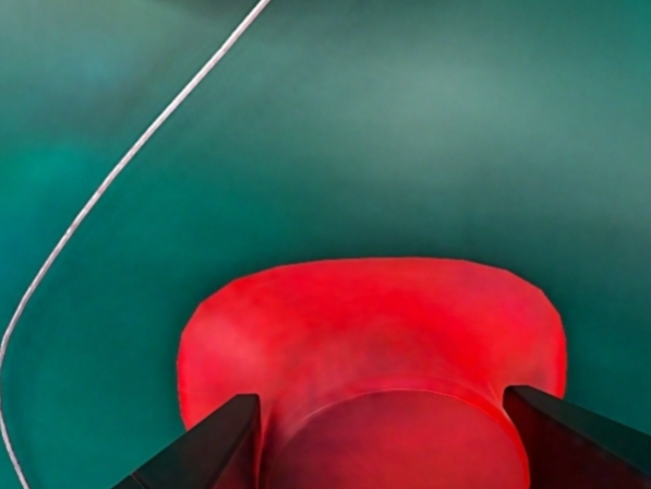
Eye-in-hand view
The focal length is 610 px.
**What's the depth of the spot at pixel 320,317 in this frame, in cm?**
Approximately 11.2 centimeters.

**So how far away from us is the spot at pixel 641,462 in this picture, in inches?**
Looks like 2.9 inches.

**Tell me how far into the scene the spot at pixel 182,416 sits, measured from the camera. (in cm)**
It's 13.1 centimeters away.

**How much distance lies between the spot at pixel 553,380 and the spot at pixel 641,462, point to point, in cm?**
Around 5.7 centimeters, point to point.

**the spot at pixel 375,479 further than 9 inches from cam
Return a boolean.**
False

